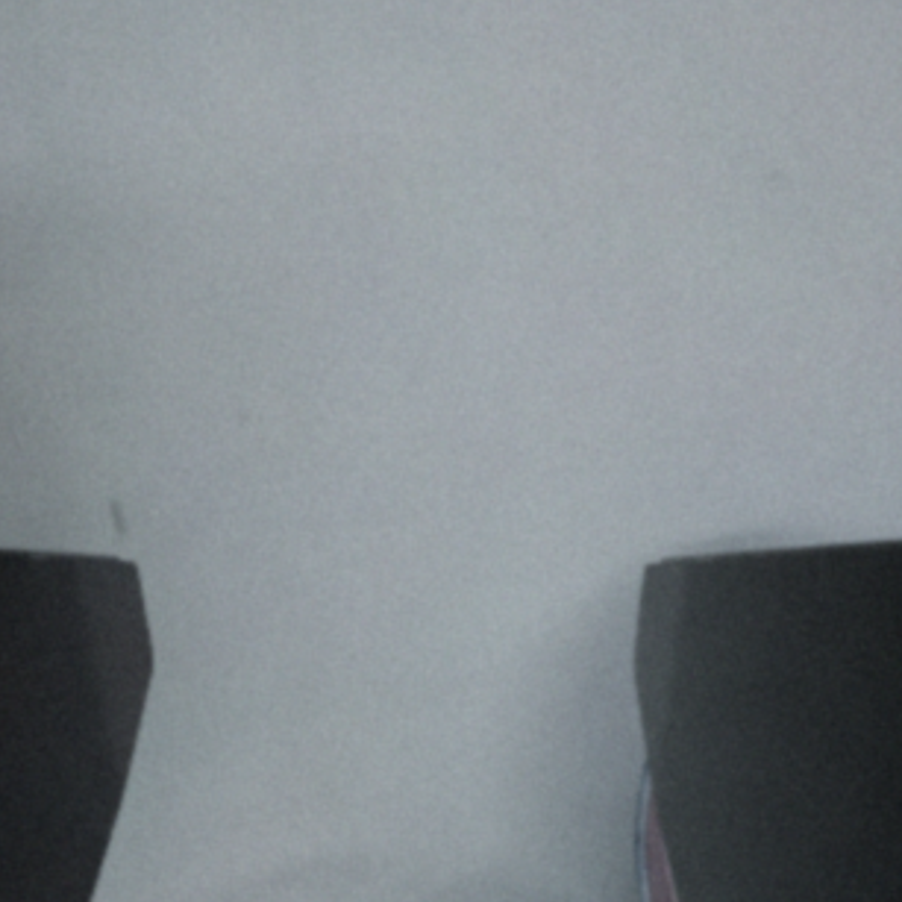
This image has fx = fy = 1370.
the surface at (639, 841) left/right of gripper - Right
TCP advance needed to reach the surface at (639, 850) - 7.8 cm
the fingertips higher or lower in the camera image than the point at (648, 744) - Higher
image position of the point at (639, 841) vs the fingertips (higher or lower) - Lower
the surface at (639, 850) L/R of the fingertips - Right
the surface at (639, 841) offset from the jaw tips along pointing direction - 7.9 cm
